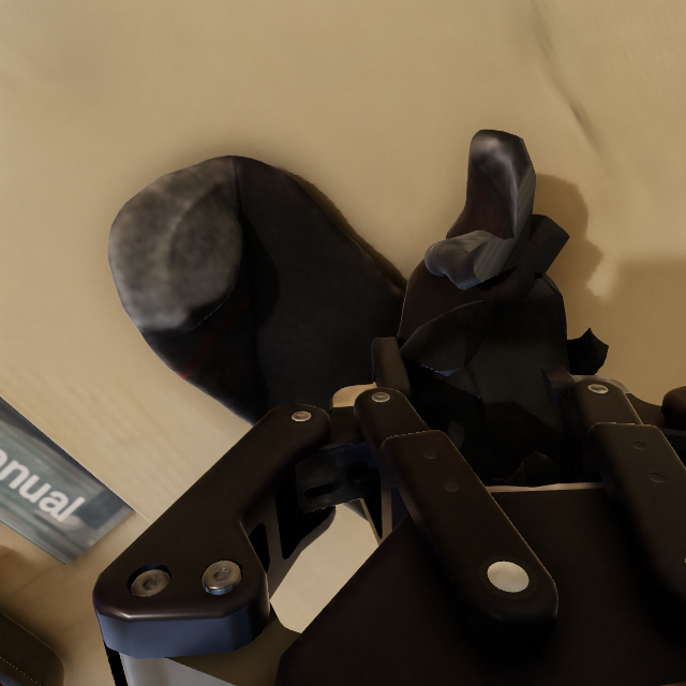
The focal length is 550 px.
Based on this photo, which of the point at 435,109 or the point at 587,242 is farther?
the point at 587,242

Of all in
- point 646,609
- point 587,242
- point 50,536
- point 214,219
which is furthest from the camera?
point 50,536

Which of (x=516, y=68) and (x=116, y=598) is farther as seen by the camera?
(x=516, y=68)

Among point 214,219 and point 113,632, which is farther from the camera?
point 214,219

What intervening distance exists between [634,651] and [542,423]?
2.68 inches

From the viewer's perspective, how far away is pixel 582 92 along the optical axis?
0.605 ft

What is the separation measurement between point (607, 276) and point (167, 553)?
0.188 m

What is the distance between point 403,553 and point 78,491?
0.711 ft

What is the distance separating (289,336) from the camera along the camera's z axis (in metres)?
0.187

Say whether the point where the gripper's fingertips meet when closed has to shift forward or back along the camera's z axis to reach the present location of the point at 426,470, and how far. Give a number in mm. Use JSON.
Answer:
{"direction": "back", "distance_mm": 80}

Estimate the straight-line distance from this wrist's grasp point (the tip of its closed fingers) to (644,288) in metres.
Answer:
0.098

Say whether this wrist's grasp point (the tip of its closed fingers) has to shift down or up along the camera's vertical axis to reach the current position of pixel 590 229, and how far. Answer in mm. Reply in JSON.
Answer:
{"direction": "up", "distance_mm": 47}

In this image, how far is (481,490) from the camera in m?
0.084

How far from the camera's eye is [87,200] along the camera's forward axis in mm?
178

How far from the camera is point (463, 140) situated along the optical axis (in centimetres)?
18.5

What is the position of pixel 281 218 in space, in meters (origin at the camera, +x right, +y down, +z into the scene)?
(-0.019, -0.039, 0.173)

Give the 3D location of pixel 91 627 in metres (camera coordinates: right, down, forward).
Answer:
(-0.129, 0.146, 0.284)

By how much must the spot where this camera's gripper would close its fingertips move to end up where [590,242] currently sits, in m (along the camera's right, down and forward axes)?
(0.059, -0.043, 0.035)

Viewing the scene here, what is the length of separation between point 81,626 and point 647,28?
35.5 centimetres

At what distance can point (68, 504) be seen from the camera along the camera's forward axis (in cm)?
25.3

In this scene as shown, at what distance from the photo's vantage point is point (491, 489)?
9.6 centimetres

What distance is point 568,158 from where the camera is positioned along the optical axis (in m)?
0.192

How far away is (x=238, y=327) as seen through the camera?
0.577ft

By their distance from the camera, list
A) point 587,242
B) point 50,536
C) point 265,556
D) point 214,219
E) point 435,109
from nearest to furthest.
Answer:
1. point 265,556
2. point 214,219
3. point 435,109
4. point 587,242
5. point 50,536

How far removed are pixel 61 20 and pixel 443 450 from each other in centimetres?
16.4

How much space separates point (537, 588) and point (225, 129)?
15.9 centimetres

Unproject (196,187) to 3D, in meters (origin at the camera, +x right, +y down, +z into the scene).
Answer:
(-0.043, -0.046, 0.162)
